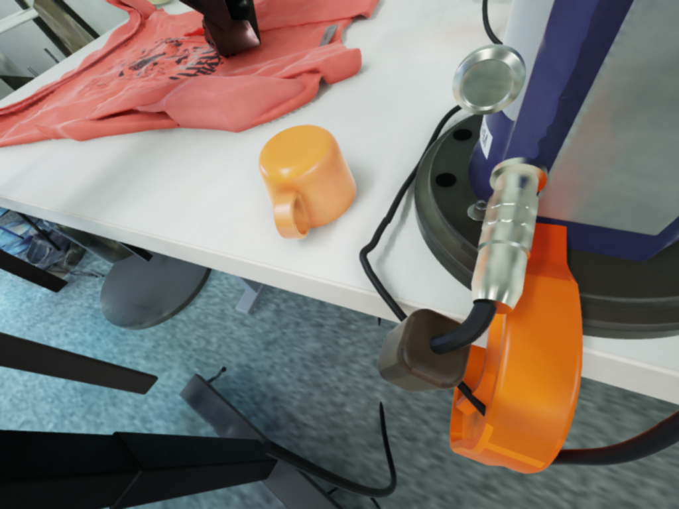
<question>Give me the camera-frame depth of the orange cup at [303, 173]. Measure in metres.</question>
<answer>0.156 meters</answer>
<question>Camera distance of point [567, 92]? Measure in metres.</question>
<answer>0.080 meters</answer>
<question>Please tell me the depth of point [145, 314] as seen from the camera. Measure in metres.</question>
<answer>1.140 meters</answer>
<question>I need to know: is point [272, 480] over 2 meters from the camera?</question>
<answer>No</answer>
